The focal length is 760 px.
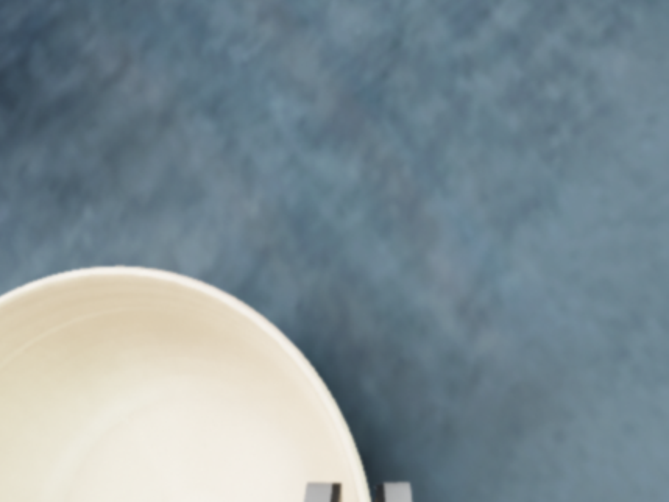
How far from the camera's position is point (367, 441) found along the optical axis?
195 mm

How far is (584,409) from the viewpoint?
0.183m

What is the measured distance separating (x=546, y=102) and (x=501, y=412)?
3.32 inches

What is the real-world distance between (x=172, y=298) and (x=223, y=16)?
0.111m

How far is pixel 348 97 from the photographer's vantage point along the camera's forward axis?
0.222 meters

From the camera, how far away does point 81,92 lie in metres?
0.248

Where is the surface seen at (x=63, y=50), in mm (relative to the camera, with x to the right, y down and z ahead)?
(-87, -65, 254)

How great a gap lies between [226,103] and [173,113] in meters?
0.017

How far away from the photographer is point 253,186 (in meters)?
0.223

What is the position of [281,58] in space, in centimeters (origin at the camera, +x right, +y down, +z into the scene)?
(-1.5, -5.8, 23.1)

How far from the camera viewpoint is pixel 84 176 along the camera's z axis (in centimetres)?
23.9

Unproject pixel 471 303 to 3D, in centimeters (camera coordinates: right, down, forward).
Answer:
(3.6, 1.4, 19.7)

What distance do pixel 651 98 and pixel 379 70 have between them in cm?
7.5

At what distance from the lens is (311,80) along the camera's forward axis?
0.227m

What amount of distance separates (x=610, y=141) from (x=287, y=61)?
96 millimetres

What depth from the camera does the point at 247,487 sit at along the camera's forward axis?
19.3cm

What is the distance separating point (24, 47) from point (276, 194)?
0.107 metres

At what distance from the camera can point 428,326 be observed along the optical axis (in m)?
0.198
